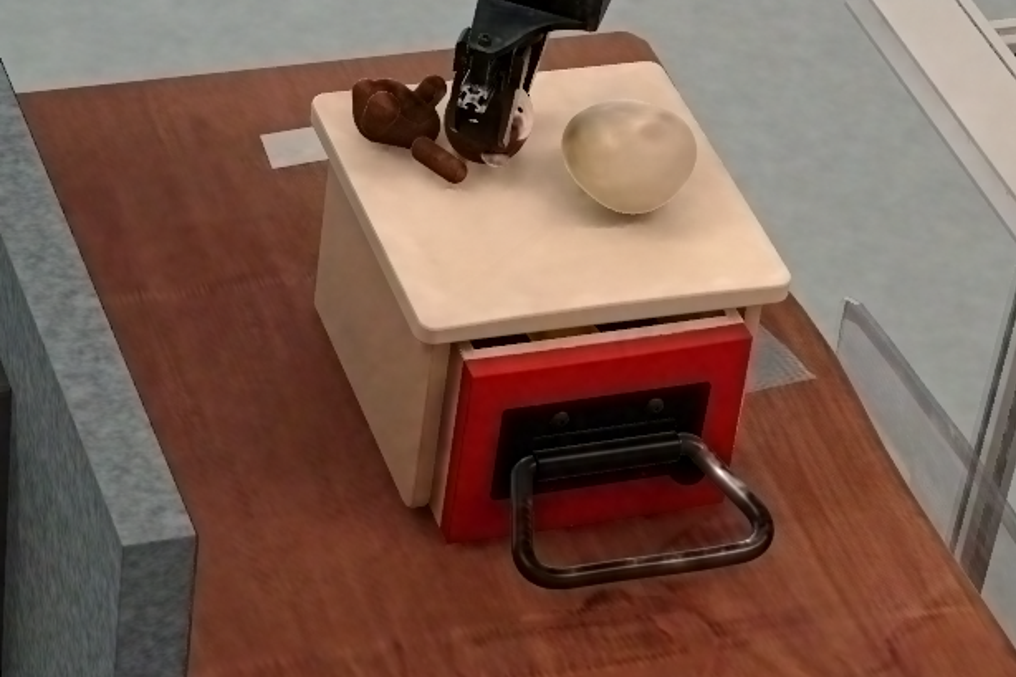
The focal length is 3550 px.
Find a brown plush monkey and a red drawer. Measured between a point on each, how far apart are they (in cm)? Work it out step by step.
Brown plush monkey: pixel (383, 103), depth ~ 137.8 cm
Red drawer: pixel (649, 406), depth ~ 135.8 cm
Offset in the image plane ~ 15.6 cm
Depth offset = 137.8 - 135.8 = 2.0 cm
Distance = sqrt(offset in the image plane**2 + depth offset**2) = sqrt(15.6**2 + 2.0**2) = 15.7 cm
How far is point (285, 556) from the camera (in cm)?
135.4
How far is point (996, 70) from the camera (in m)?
1.640
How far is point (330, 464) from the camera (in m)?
1.399
